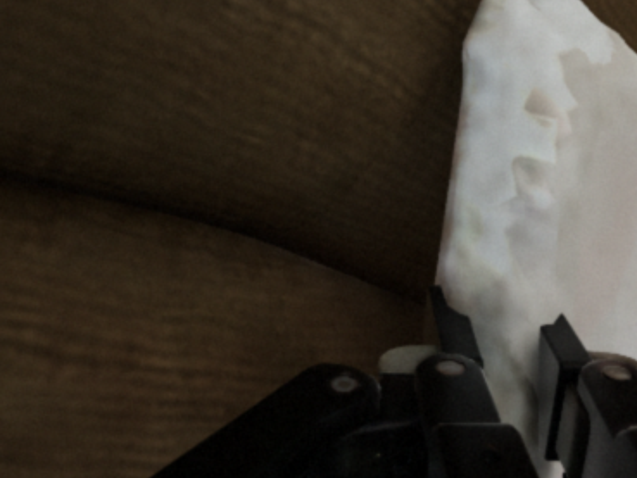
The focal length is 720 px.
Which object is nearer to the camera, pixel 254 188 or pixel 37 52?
pixel 37 52

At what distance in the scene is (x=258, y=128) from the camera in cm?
15.7

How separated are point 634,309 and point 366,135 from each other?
0.306 ft

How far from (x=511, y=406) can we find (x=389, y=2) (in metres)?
0.094

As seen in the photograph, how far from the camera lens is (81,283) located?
0.145m

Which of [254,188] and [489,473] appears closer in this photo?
[489,473]

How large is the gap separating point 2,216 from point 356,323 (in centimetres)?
9.7

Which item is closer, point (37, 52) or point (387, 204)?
point (37, 52)

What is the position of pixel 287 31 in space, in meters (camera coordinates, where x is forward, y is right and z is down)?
(0.153, -0.006, -0.044)

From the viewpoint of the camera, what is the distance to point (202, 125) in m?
0.151

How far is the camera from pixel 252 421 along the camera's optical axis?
0.106 m

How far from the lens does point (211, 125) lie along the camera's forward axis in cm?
15.2

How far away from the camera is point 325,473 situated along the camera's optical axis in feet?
0.383

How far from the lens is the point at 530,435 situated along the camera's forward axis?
14.1 centimetres

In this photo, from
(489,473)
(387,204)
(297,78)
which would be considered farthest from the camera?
(387,204)

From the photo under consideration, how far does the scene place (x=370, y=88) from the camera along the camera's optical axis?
0.553ft

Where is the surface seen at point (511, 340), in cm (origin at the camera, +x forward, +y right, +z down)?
(14.3, 3.9, 2.0)

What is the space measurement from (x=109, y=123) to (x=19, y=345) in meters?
0.045

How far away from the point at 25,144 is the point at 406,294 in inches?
5.31

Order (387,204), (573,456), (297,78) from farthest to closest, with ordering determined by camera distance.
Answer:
(387,204), (297,78), (573,456)

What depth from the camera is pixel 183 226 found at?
0.167m

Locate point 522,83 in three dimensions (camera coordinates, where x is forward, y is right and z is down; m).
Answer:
(0.153, 0.044, -0.033)

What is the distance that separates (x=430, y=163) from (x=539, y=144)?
5.8cm
